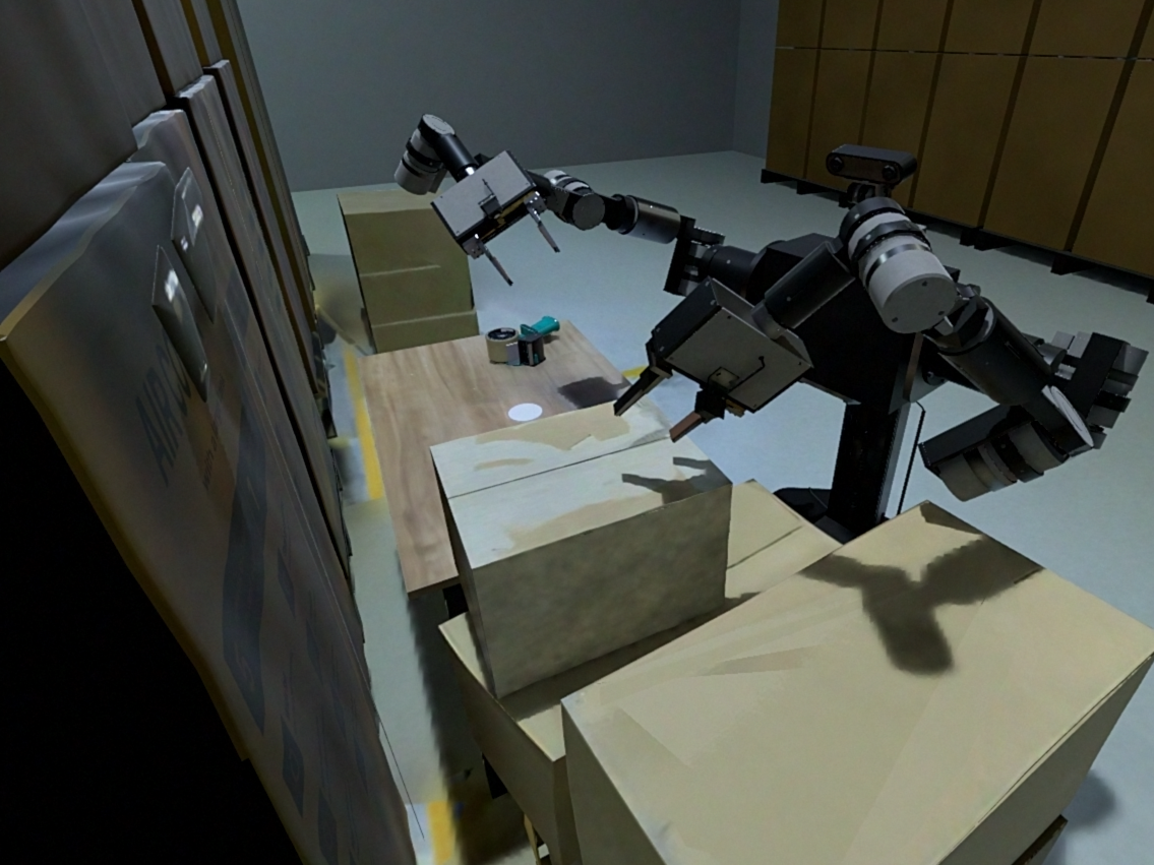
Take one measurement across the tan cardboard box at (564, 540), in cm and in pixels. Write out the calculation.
Actual size ≈ 30.1 cm
Endpoints: (458, 574), (731, 488)
Size in pixels = √((731 − 458)² + (574 − 488)²) = 286 px
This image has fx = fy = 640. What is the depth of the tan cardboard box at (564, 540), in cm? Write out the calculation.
Distance = focal length × actual size ÷ size in pixels = 640 × 30.1 ÷ 286 = 67.4 cm
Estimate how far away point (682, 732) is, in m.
0.531
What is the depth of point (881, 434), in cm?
158.2
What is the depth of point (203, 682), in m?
0.386
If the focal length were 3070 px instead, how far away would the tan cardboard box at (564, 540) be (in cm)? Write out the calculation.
Distance = focal length × actual size ÷ size in pixels = 3070 × 30.1 ÷ 286 = 323.1 cm
